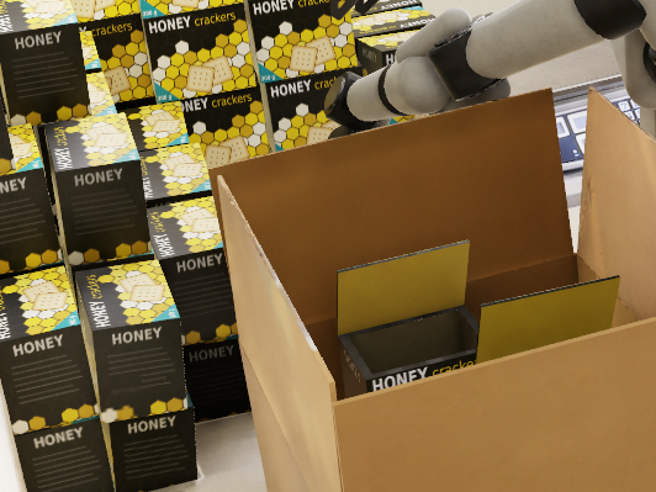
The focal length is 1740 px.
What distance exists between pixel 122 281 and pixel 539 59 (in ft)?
1.865

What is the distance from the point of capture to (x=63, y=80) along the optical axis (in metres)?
2.129

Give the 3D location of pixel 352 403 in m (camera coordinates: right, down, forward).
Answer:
(0.019, 0.123, 1.355)

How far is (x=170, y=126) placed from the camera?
94.53 inches

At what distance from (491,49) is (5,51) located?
62.1cm

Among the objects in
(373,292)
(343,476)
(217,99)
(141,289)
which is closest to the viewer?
(343,476)

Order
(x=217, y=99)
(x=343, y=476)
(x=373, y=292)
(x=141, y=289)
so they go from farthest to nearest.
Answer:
1. (x=217, y=99)
2. (x=141, y=289)
3. (x=373, y=292)
4. (x=343, y=476)

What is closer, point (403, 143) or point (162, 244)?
point (403, 143)

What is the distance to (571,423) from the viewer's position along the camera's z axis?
143.5 cm

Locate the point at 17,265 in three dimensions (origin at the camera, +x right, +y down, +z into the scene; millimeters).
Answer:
(-367, 23, 2064)

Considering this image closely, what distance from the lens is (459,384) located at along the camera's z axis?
1375mm

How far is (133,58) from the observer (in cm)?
245.2

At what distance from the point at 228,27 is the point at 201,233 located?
434 millimetres

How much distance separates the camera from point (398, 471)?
1.410 metres

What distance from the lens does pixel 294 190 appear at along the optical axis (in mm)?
1820

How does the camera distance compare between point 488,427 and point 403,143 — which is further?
point 403,143

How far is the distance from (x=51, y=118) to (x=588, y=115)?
2.259 ft

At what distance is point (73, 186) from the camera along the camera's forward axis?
2.025 meters

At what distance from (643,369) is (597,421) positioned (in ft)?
0.194

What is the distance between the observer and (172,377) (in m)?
1.997

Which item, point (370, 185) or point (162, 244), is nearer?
point (370, 185)

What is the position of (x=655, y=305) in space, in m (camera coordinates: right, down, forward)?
(0.326, 0.059, 1.730)

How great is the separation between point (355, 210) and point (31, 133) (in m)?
0.482
